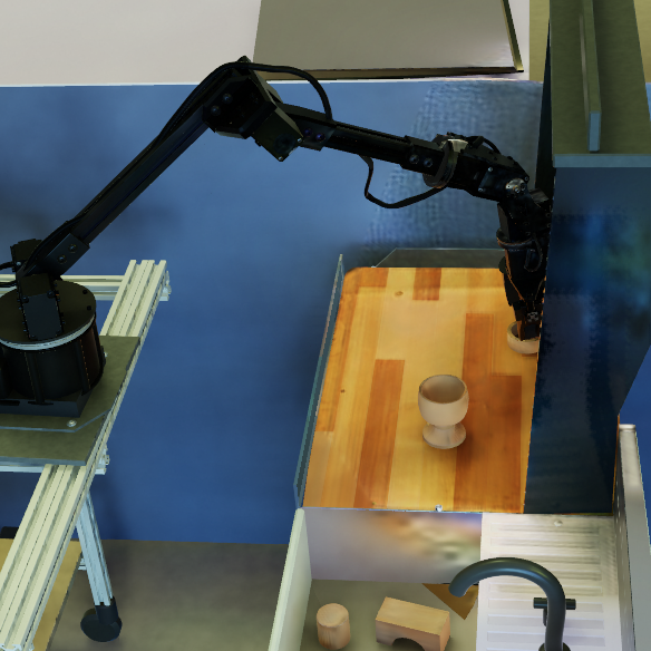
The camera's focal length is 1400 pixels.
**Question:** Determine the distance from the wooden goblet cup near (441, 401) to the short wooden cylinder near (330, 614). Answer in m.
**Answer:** 0.23

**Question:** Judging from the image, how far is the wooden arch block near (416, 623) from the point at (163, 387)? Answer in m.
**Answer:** 0.69

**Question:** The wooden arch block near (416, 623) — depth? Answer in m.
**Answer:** 1.24

